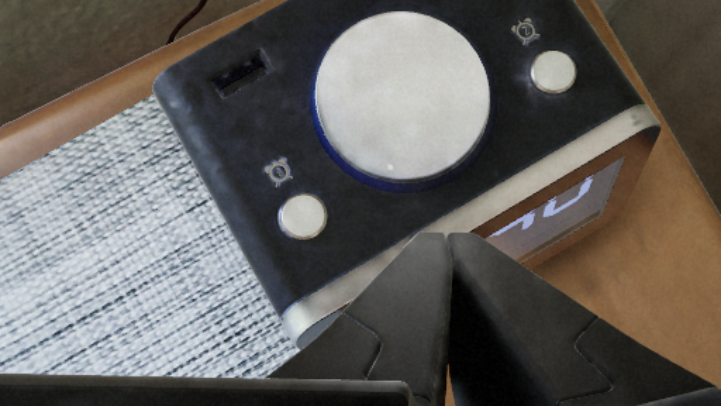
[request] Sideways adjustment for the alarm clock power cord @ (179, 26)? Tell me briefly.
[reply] Best guess: 9.0 cm left.
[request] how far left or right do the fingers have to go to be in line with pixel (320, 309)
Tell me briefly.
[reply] It comes to 2.2 cm left.
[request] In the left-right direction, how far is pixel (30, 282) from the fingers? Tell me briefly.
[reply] About 11.6 cm left.
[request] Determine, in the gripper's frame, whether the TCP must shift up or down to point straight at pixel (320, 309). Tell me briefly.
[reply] It's down.
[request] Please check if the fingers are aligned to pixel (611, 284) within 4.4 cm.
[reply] nope
